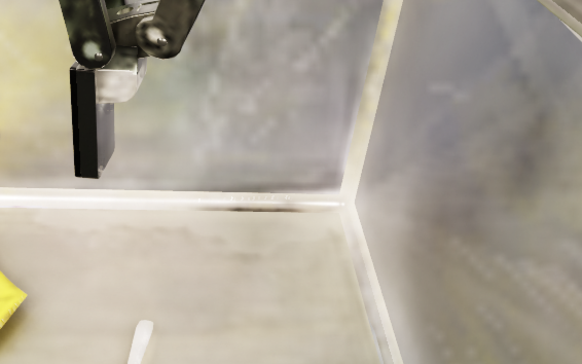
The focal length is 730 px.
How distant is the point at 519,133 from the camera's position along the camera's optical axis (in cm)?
28.3

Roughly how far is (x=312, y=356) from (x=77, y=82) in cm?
24.1

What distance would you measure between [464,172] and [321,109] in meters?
0.16

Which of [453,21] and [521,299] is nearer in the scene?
[521,299]

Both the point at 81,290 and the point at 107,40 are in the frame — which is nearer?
the point at 107,40

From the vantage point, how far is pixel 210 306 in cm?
42.7

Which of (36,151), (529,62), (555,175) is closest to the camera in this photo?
(555,175)

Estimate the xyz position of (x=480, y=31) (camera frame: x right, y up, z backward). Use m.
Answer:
(0.084, 0.067, -0.323)

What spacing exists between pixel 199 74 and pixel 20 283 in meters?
0.16

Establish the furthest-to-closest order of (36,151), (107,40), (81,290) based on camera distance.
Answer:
(36,151), (81,290), (107,40)

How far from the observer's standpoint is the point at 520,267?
277mm

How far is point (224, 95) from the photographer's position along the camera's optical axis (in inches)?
18.02

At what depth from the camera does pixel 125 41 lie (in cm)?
20.9

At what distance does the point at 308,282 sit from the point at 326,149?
93mm

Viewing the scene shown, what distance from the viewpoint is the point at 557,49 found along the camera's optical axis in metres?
0.26

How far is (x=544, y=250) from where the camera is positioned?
26.1cm

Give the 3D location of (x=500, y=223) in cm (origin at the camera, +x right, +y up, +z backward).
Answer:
(8.5, -1.7, -29.5)

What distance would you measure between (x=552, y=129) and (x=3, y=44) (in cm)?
31.3

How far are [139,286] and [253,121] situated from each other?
0.415 ft

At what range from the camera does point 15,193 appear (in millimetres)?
477

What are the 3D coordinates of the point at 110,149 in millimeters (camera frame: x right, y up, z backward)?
(-60, 11, -240)

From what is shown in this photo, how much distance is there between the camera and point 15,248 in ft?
1.47

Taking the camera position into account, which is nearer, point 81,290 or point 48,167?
point 81,290
